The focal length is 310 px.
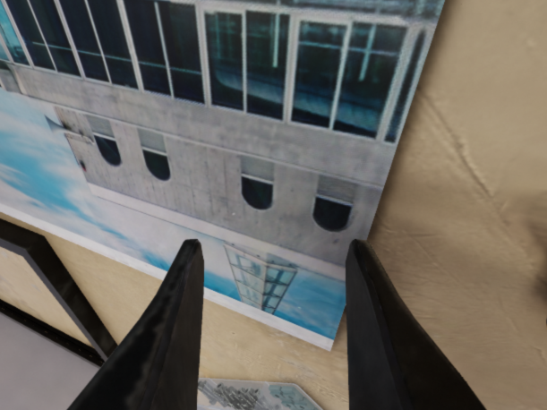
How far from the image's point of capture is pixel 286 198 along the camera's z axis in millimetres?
146

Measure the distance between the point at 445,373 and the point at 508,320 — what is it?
0.104m

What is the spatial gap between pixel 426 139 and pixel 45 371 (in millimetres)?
743

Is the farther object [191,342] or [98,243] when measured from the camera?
[98,243]

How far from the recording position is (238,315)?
25.3 centimetres

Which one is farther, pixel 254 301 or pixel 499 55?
pixel 254 301

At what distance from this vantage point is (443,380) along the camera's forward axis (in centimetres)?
7.1

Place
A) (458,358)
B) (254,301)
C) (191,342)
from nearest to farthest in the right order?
(191,342) < (458,358) < (254,301)

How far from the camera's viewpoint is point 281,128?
12.4 centimetres

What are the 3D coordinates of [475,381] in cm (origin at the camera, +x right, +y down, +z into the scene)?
(11.8, 10.3, 18.3)

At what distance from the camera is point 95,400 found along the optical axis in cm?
6.6

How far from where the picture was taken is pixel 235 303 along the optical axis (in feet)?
0.746

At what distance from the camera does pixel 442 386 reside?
6.9cm

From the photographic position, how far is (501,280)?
135 millimetres

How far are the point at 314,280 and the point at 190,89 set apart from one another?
4.61 inches

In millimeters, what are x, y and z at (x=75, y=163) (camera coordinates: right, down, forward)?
(-129, -27, 200)

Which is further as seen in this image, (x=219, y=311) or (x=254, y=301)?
(x=219, y=311)

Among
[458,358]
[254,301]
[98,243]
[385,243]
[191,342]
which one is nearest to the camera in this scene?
[191,342]

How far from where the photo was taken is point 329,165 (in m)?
0.126

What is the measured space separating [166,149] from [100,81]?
0.143ft

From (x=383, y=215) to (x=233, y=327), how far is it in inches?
7.35

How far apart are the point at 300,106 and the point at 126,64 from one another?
0.268ft

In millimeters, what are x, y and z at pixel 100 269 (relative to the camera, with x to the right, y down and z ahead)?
(-177, 66, 315)
